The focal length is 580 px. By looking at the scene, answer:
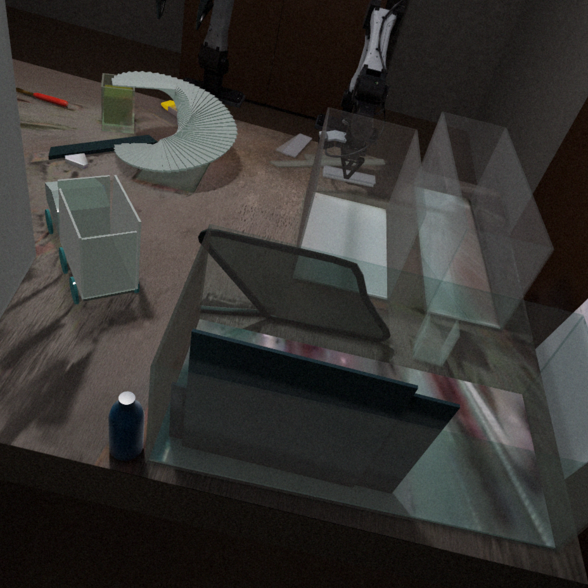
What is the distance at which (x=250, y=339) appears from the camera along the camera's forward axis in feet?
3.71

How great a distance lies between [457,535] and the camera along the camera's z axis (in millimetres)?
920

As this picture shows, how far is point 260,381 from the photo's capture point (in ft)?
2.48

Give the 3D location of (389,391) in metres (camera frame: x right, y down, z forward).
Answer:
(0.121, 0.123, 0.722)

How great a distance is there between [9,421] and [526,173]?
8.170 feet

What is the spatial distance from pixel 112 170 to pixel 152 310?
1.631 feet

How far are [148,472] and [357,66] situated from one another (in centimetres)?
297.7

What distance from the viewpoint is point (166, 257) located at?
126.4cm

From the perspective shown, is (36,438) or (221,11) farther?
(221,11)

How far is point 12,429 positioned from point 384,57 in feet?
3.96

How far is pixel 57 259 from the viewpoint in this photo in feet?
3.91

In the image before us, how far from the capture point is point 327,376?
722mm

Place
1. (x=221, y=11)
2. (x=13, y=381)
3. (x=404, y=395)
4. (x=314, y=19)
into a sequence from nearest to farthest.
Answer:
1. (x=404, y=395)
2. (x=13, y=381)
3. (x=221, y=11)
4. (x=314, y=19)

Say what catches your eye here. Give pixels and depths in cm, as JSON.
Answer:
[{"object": "glass tank", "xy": [466, 343], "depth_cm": 109.7}, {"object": "green glass container", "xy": [115, 106], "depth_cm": 154.3}, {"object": "truck model", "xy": [76, 199], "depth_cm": 113.3}, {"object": "blue bottle", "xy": [130, 445], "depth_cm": 87.2}, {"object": "stacked slat fan sculpture", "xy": [197, 151], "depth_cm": 145.1}]

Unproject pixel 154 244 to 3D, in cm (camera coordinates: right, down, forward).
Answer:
(-30.9, -11.0, 128.7)

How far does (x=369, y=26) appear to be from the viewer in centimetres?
158.7

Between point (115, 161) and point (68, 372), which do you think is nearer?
point (68, 372)

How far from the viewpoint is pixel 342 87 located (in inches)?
135.18
